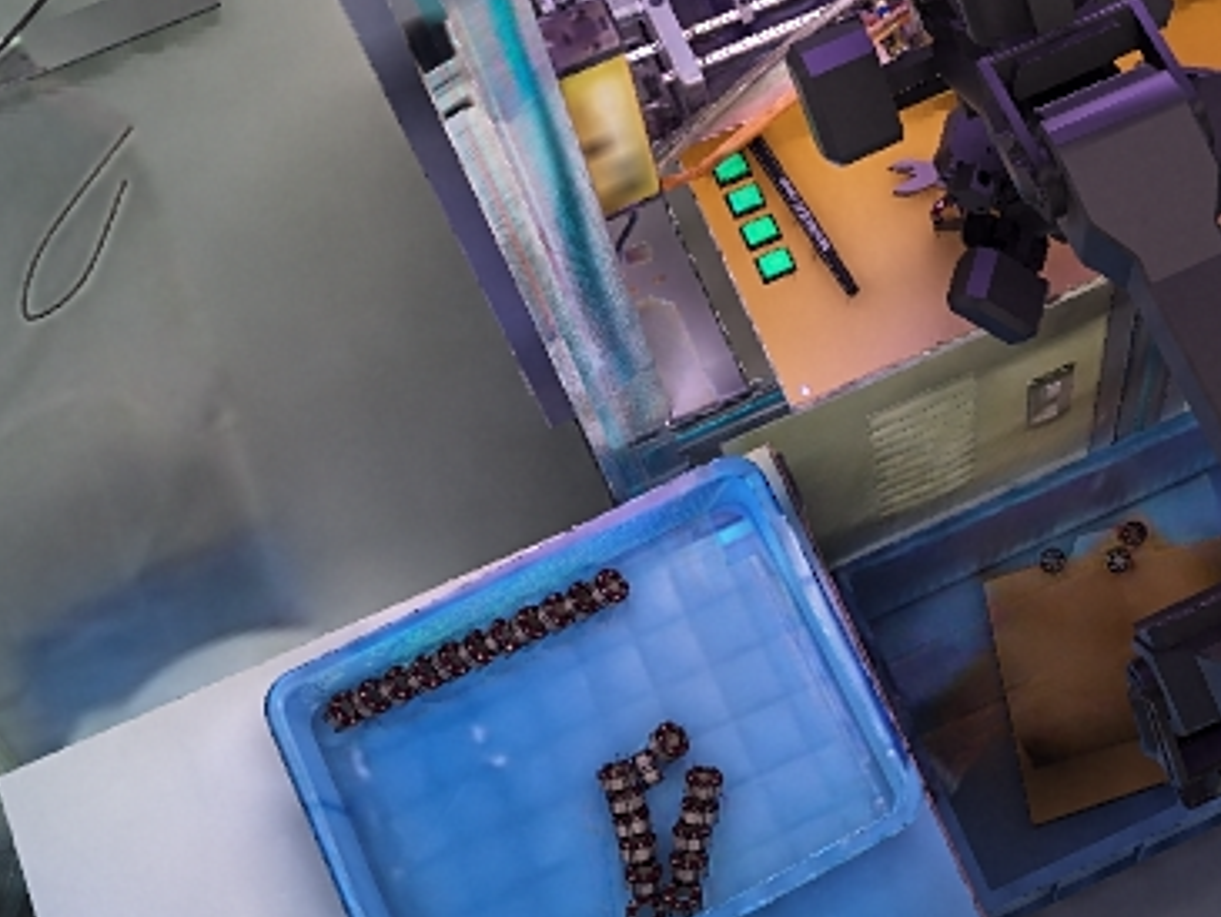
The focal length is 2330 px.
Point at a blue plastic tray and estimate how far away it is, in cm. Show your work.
Location: (443, 875)
Opposite edges: (334, 885), (846, 630)
Apparent size = √((846 - 334)² + (885 - 630)²) = 572 px
Real size ≈ 38.3 cm
Depth = focal length × real size / apparent size = 2330 × 38.3 / 572 = 156.0 cm
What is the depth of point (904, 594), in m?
2.368
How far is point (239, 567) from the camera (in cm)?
243.6
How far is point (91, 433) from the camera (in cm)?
249.7
